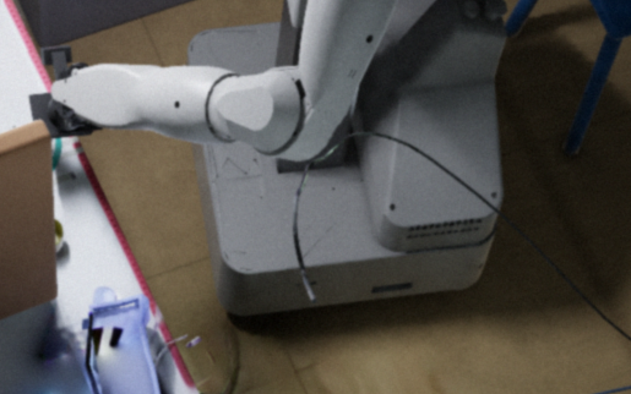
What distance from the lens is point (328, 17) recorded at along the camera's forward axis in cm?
304.3

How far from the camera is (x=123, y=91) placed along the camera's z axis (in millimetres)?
3317

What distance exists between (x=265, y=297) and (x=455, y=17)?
66.5 centimetres

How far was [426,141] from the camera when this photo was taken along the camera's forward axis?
4.124 m

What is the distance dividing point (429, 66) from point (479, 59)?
0.087m

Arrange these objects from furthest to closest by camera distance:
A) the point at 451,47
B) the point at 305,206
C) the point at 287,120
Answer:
the point at 305,206 → the point at 451,47 → the point at 287,120

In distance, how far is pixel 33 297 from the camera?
352.6cm

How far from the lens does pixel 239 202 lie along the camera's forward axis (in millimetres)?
4244

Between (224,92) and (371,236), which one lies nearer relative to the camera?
(224,92)

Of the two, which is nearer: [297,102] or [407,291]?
[297,102]

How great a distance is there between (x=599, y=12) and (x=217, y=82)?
1.195 m

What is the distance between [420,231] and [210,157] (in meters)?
0.413

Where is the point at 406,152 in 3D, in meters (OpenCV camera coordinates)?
(0.156, -0.077, 4.120)

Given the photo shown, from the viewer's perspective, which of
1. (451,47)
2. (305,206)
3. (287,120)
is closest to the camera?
(287,120)

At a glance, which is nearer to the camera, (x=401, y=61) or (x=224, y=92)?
(x=224, y=92)

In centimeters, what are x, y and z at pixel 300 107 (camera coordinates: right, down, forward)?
(-1.9, -11.7, 309.6)

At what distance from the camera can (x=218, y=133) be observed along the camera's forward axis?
3206 mm

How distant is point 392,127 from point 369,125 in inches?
3.33

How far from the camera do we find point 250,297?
428.1cm

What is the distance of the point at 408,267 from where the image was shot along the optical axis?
14.033 feet

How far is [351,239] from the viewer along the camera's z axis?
423.0 cm

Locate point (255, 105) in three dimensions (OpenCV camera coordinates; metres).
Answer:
(-0.078, -0.119, 3.108)

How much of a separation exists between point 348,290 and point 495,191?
35.6 cm
